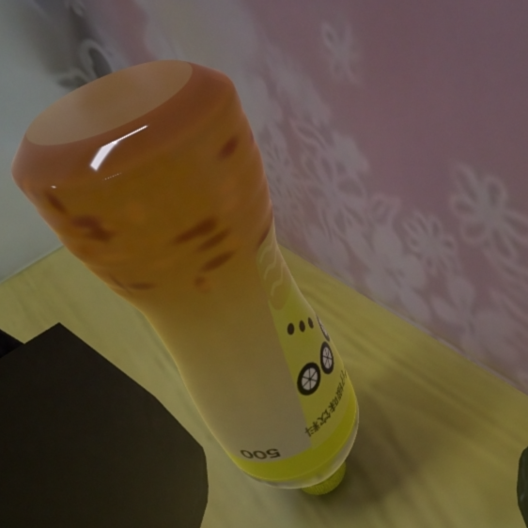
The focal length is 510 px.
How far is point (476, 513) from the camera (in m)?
0.257
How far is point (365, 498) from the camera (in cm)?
27.6
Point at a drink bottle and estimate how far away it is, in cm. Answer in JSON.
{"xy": [142, 213], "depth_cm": 13.1}
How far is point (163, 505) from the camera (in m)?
0.072
